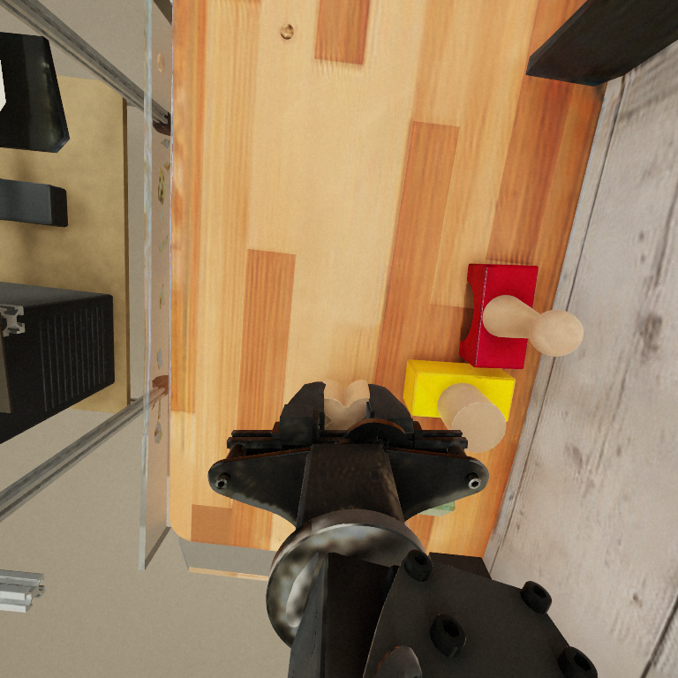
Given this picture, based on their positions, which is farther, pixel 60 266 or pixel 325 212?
pixel 60 266

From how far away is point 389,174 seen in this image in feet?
0.701

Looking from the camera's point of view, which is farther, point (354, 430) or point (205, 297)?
point (205, 297)

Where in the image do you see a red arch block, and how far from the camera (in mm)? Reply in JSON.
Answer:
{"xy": [494, 349], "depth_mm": 206}

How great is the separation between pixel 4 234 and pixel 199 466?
2.001ft

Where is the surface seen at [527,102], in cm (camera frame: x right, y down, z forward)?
(11.0, -13.7, 20.5)

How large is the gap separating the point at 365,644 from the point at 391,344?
0.609 ft

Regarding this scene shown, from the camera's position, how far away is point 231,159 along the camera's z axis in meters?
0.212

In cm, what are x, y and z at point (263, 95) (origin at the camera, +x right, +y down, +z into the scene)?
(-4.4, -14.1, 20.5)

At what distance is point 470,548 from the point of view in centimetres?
27.1

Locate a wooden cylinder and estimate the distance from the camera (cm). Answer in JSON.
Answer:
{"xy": [489, 422], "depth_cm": 18.4}

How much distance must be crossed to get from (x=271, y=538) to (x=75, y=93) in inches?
26.80

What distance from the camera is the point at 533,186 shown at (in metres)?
0.215

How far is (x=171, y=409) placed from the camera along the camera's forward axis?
0.248 meters

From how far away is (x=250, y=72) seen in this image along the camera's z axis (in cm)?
20.2

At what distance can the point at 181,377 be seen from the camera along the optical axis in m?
0.243

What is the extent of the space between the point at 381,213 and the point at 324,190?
38 millimetres

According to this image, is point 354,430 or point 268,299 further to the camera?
point 268,299

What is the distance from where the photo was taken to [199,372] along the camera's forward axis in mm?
242
